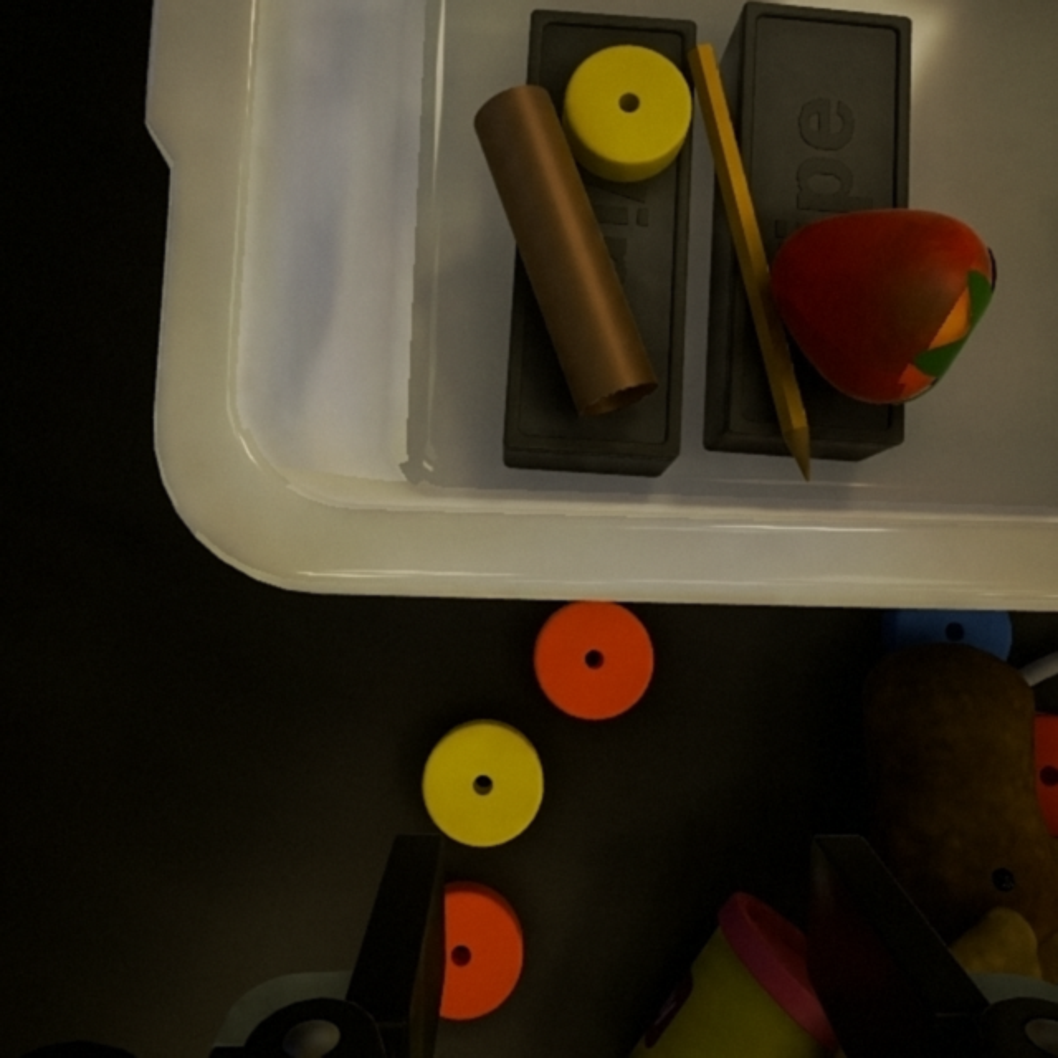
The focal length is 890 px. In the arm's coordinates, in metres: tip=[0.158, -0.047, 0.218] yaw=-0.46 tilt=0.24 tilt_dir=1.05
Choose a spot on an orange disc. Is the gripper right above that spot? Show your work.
Orange disc: pixel (556, 642)
Where the gripper would land: (569, 751)
Gap right in the picture ≈ -0.004 m
Gap up in the picture ≈ 0.031 m
Picture right, in the arm's axes = (cos(yaw), sin(yaw)) = (cos(-0.46), sin(-0.46)) = (0.896, -0.444)
Picture up, in the arm's axes = (-sin(yaw), cos(yaw)) = (0.444, 0.896)
Move = gap right × picture right + gap up × picture up = -0.004 × (0.896, -0.444) + 0.031 × (0.444, 0.896) = (0.010, 0.030) m
Target = tip + move = (0.158, -0.047) + (0.010, 0.030) = (0.168, -0.017) m
Length of the move = √(0.010² + 0.030²) = 0.032 m
Lined up (within 0.02 m)? 0.032 ≥ 0.02, so no
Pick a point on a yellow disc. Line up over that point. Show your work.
Yellow disc: pixel (471, 822)
Where the gripper would land: (569, 751)
Gap right in the picture ≈ -0.028 m
Gap up in the picture ≈ -0.017 m
Picture right, in the arm's axes = (cos(yaw), sin(yaw)) = (cos(-0.46), sin(-0.46)) = (0.896, -0.444)
Picture up, in the arm's axes = (-sin(yaw), cos(yaw)) = (0.444, 0.896)
Move = gap right × picture right + gap up × picture up = -0.028 × (0.896, -0.444) + (-0.017) × (0.444, 0.896) = (-0.033, -0.003) m
Target = tip + move = (0.158, -0.047) + (-0.033, -0.003) = (0.125, -0.050) m
Length of the move = √((-0.033)² + (-0.003)²) = 0.033 m
Already lined up (within 0.02 m)? 0.033 ≥ 0.02, so no
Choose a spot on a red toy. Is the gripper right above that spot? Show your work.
Red toy: pixel (843, 306)
Where the gripper would land: (569, 751)
Gap right in the picture ≈ 0.061 m
Gap up in the picture ≈ 0.111 m
Picture right, in the arm's axes = (cos(yaw), sin(yaw)) = (cos(-0.46), sin(-0.46)) = (0.896, -0.444)
Picture up, in the arm's axes = (-sin(yaw), cos(yaw)) = (0.444, 0.896)
Move = gap right × picture right + gap up × picture up = 0.061 × (0.896, -0.444) + 0.111 × (0.444, 0.896) = (0.104, 0.072) m
Target = tip + move = (0.158, -0.047) + (0.104, 0.072) = (0.262, 0.025) m
Length of the move = √(0.104² + 0.072²) = 0.126 m
Lined up (within 0.02 m)? 0.126 ≥ 0.02, so no
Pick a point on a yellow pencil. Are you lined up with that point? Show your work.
Yellow pencil: pixel (736, 200)
Where the gripper would land: (569, 751)
Gap right in the picture ≈ 0.043 m
Gap up in the picture ≈ 0.149 m
Picture right, in the arm's axes = (cos(yaw), sin(yaw)) = (cos(-0.46), sin(-0.46)) = (0.896, -0.444)
Picture up, in the arm's axes = (-sin(yaw), cos(yaw)) = (0.444, 0.896)
Move = gap right × picture right + gap up × picture up = 0.043 × (0.896, -0.444) + 0.149 × (0.444, 0.896) = (0.105, 0.114) m
Target = tip + move = (0.158, -0.047) + (0.105, 0.114) = (0.263, 0.067) m
Length of the move = √(0.105² + 0.114²) = 0.155 m
Lined up (within 0.02 m)? 0.155 ≥ 0.02, so no
